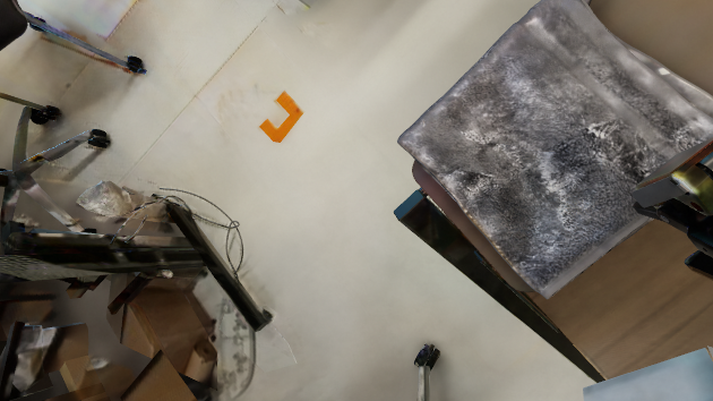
Is the gray cloth seen at column 557, row 199 in excess of 0.8m from the lens? No.
How far does the camera sit from the spot at column 668, row 253? 0.401m.
How far does the camera sit from the spot at column 427, row 353? 1.092m.
Depth of the spot at column 527, row 368 from the viewer? 1.071m.
Estimate the distance that separates the spot at column 366, row 397 and the gray cloth seen at column 557, row 199. 1.075m.
